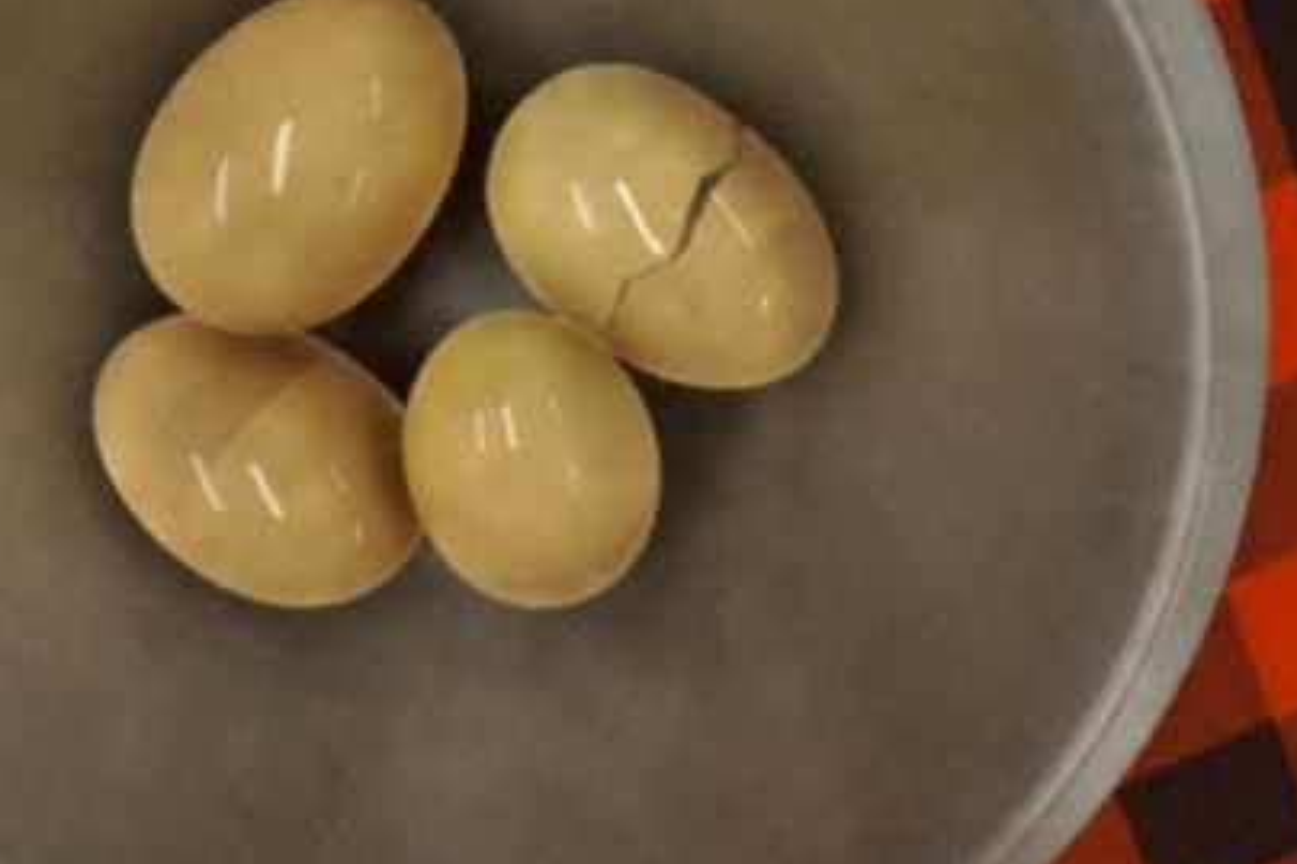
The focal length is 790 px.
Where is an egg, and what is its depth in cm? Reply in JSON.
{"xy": [537, 409], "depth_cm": 11.3}
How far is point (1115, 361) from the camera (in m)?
0.097
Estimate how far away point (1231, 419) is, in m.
0.090
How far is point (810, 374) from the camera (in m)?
0.149
